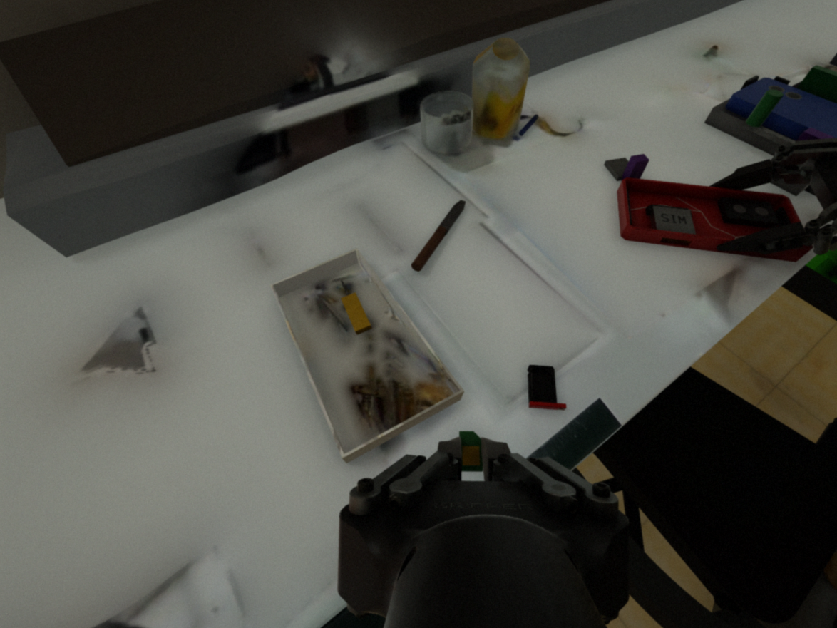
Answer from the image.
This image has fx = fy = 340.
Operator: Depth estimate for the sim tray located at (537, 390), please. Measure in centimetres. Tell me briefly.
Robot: Roughly 26.4 cm.
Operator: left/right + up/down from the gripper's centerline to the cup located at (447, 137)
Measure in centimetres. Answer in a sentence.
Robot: I'd say 2.2 cm left and 31.6 cm up.
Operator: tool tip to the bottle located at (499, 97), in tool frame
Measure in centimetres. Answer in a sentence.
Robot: Move 3.9 cm right, 35.0 cm up and 15.8 cm forward.
